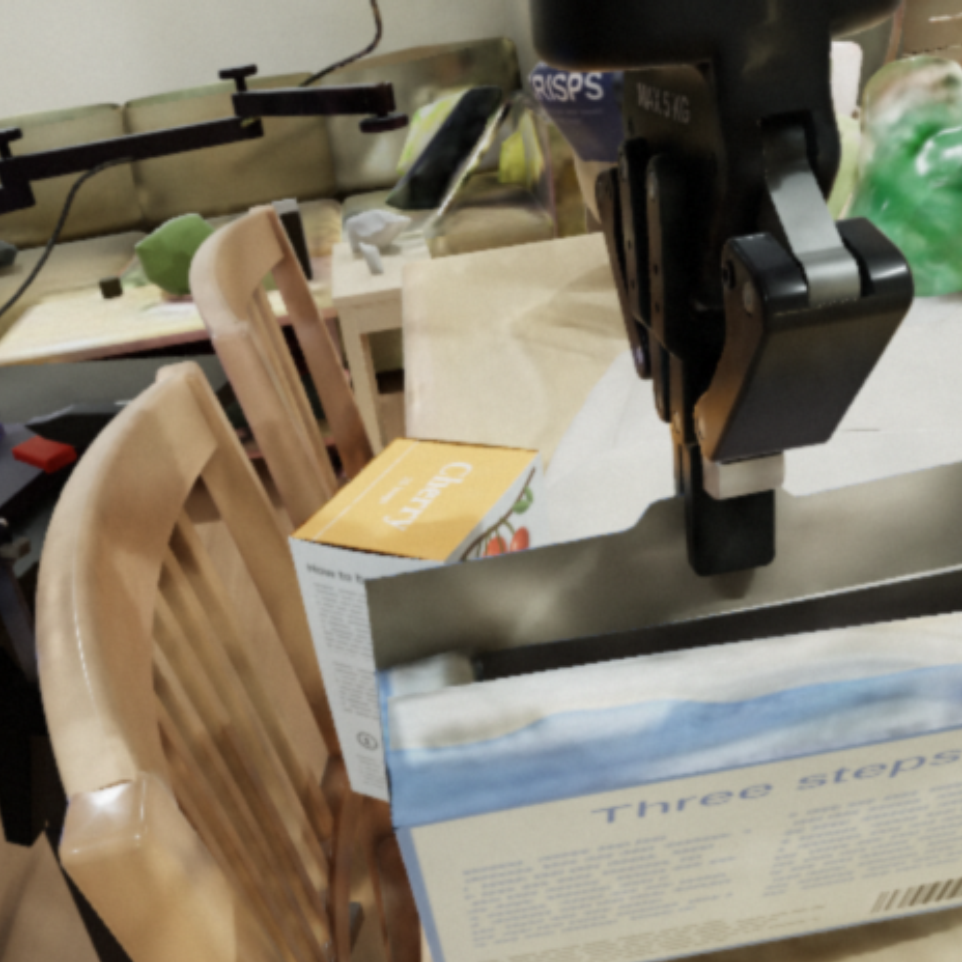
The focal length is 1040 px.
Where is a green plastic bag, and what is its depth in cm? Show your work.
Position in the image: (958, 224)
Opposite edges: (898, 60), (935, 296)
Apparent size = √((935 - 898)² + (296 - 60)²) = 239 px
Actual size ≈ 21.3 cm
Depth = focal length × actual size / apparent size = 1040 × 21.3 / 239 = 92.7 cm
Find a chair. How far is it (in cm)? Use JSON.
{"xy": [293, 461], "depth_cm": 79.9}
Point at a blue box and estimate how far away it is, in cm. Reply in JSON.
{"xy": [911, 795], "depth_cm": 27.8}
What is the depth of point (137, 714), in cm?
41.4
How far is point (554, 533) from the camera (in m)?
0.553
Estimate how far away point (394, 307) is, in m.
2.020
